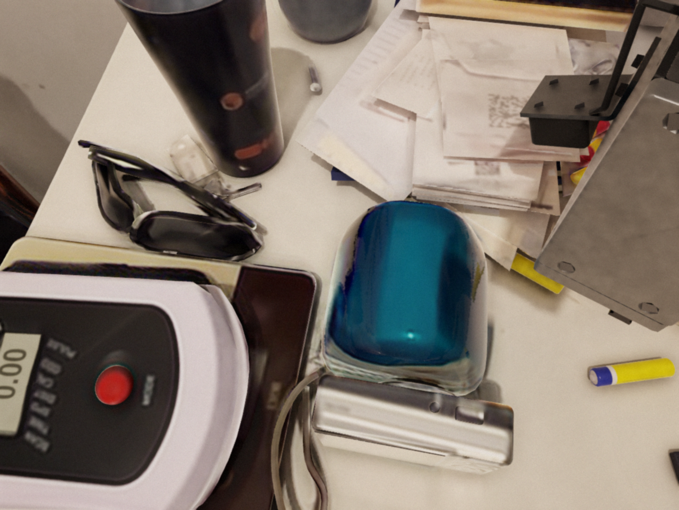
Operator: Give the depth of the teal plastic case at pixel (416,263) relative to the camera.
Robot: 24.4 centimetres
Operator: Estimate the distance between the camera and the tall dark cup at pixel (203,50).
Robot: 24.1 centimetres
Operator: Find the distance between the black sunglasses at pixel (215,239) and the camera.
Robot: 31.1 centimetres
